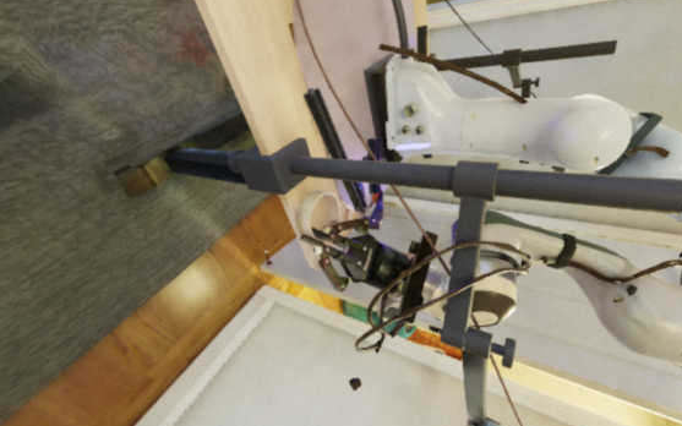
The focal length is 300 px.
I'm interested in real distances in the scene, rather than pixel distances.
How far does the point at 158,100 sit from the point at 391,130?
34.37 inches

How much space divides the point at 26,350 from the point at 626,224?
224.8cm

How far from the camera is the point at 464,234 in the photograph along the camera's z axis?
322 millimetres

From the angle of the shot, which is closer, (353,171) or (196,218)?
(353,171)

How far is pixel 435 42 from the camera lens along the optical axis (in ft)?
4.300

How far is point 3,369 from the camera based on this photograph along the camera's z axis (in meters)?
0.858

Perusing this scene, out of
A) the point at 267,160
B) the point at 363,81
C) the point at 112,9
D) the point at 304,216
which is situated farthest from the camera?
the point at 112,9

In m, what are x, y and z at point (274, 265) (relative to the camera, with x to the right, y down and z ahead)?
(-0.323, 0.260, 1.537)

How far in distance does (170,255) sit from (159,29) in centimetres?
78.2

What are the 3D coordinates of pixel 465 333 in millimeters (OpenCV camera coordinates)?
(136, 130, 324)

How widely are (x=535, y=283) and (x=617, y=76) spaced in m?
0.814

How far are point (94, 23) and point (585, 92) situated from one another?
1.669m

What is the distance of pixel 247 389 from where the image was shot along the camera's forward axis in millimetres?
1191

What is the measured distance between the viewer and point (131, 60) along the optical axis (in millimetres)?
980

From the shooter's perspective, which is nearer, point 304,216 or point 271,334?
point 304,216

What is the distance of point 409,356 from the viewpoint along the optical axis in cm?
111.9

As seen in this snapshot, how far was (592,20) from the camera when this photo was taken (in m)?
1.009

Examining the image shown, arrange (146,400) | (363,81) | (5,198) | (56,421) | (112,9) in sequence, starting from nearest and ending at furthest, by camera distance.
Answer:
(363,81) → (5,198) → (112,9) → (56,421) → (146,400)

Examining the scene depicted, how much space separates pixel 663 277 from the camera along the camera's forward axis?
1091 mm

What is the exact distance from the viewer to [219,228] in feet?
4.382

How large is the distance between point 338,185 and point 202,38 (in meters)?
0.966

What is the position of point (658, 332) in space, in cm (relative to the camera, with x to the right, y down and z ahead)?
(40.9, 15.4, 37.6)

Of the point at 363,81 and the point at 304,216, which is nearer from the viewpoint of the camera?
the point at 304,216
